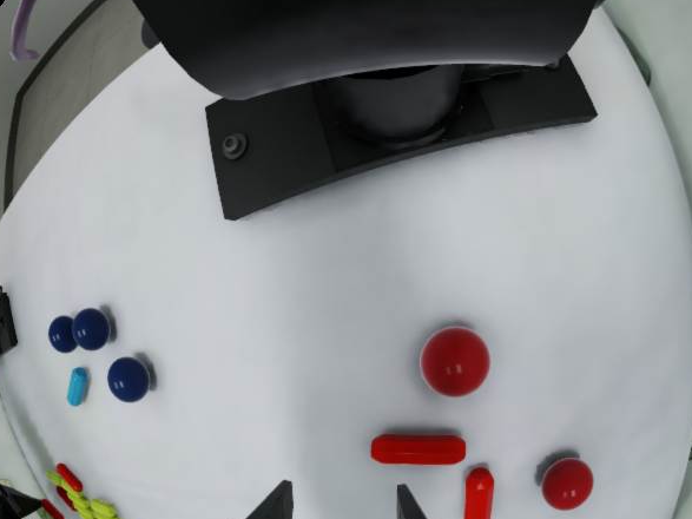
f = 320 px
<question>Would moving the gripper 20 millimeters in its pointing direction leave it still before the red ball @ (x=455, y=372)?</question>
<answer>Yes.</answer>
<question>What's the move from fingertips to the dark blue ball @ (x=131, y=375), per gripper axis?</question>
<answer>Left by 152 millimeters, up by 28 millimeters, forward by 76 millimeters.</answer>
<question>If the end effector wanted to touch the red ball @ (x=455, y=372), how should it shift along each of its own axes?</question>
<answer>Right by 45 millimeters, up by 47 millimeters, forward by 32 millimeters.</answer>
